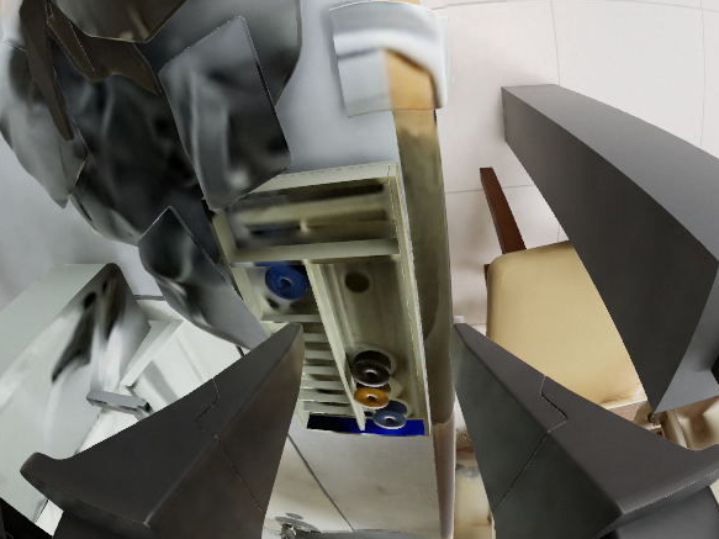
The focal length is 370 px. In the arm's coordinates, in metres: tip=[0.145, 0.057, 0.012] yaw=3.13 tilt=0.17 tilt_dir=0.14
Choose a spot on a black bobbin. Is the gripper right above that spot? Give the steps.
Black bobbin: pixel (366, 368)
Spot straight below the gripper: (398, 232)
Gap right in the picture: about -0.012 m
Gap up in the picture: about -0.079 m
Picture right, in the arm's axes = (cos(yaw), sin(yaw)) = (cos(3.13), sin(3.13)) = (-1.000, 0.012)
Picture up, in the arm's axes = (-sin(yaw), cos(yaw)) = (-0.012, -1.000)
Move = gap right * picture right + gap up * picture up = -0.012 * (-1.000, 0.012) + (-0.079) * (-0.012, -1.000) = (0.013, 0.079) m
New position = tip + move = (0.145, 0.057) + (0.013, 0.079) = (0.158, 0.136) m
Length of the move = sqrt(0.013^2 + 0.079^2) = 0.080 m
Lined up (within 0.02 m)? 0.080 >= 0.02, so no
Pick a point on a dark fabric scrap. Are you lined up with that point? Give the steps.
Dark fabric scrap: pixel (117, 5)
Spot straight below the gripper: (398, 232)
Gap right in the picture: about -0.094 m
Gap up in the picture: about 0.100 m
Picture right, in the arm's axes = (cos(yaw), sin(yaw)) = (cos(3.13), sin(3.13)) = (-1.000, 0.012)
Picture up, in the arm's axes = (-sin(yaw), cos(yaw)) = (-0.012, -1.000)
Move = gap right * picture right + gap up * picture up = -0.094 * (-1.000, 0.012) + 0.100 * (-0.012, -1.000) = (0.093, -0.101) m
New position = tip + move = (0.145, 0.057) + (0.093, -0.101) = (0.238, -0.044) m
Length of the move = sqrt(0.093^2 + (-0.101)^2) = 0.137 m
Lined up (within 0.02 m)? 0.137 >= 0.02, so no
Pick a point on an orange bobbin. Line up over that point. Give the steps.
Orange bobbin: pixel (366, 394)
Spot straight below the gripper: (398, 232)
Gap right in the picture: about -0.012 m
Gap up in the picture: about -0.103 m
Picture right, in the arm's axes = (cos(yaw), sin(yaw)) = (cos(3.13), sin(3.13)) = (-1.000, 0.012)
Picture up, in the arm's axes = (-sin(yaw), cos(yaw)) = (-0.012, -1.000)
Move = gap right * picture right + gap up * picture up = -0.012 * (-1.000, 0.012) + (-0.103) * (-0.012, -1.000) = (0.013, 0.103) m
New position = tip + move = (0.145, 0.057) + (0.013, 0.103) = (0.158, 0.160) m
Length of the move = sqrt(0.013^2 + 0.103^2) = 0.104 m
Lined up before the move (within 0.02 m)? 0.104 >= 0.02, so no
